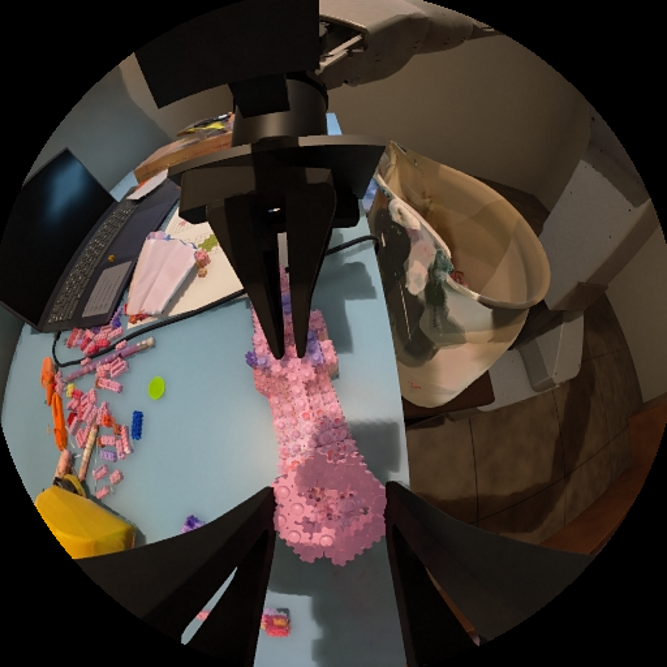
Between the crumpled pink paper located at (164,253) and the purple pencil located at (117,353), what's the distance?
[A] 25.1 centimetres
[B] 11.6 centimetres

B

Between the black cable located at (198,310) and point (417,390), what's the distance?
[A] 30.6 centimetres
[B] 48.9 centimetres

A

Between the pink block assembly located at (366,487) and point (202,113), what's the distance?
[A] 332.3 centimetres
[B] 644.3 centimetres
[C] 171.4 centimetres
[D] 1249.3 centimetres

C

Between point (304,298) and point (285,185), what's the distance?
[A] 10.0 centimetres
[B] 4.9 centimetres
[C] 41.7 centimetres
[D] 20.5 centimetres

B

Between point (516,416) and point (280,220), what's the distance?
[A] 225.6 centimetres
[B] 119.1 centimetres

B

